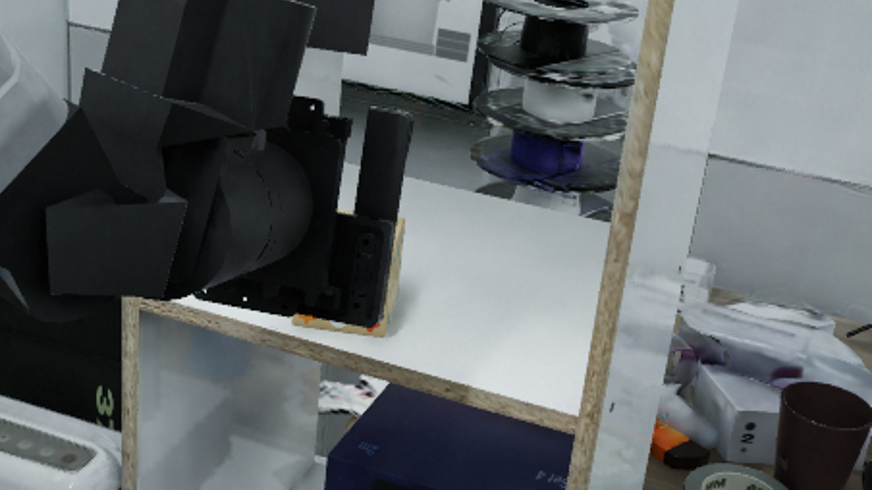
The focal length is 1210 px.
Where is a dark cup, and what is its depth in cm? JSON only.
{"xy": [838, 425], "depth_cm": 124.2}
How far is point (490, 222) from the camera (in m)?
0.921
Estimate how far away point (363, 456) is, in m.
0.833
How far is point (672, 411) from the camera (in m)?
1.355
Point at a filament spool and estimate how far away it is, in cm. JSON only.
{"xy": [583, 116], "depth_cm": 152.0}
